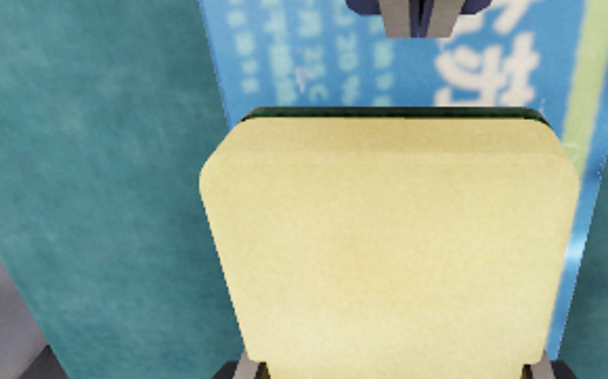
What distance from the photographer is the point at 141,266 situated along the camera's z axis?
0.900 ft

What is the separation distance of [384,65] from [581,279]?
175mm

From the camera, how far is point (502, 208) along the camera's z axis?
8.7 centimetres

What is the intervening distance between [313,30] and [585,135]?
7.2cm

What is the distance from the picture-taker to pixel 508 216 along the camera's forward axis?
87mm

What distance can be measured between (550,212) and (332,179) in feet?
0.138

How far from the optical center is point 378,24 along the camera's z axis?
0.115m

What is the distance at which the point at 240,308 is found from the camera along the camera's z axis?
113 millimetres

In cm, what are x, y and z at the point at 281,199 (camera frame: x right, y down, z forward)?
(-0.3, 0.3, 9.6)

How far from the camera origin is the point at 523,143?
0.086 meters

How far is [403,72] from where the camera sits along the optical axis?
11.9 centimetres

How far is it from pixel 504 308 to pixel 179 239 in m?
0.191

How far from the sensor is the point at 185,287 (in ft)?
0.907

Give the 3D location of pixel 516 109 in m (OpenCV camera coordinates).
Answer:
(0.047, -0.017, 0.101)

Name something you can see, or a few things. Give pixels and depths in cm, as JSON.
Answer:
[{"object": "yellow sponge", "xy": [332, 248], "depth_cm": 9.9}]
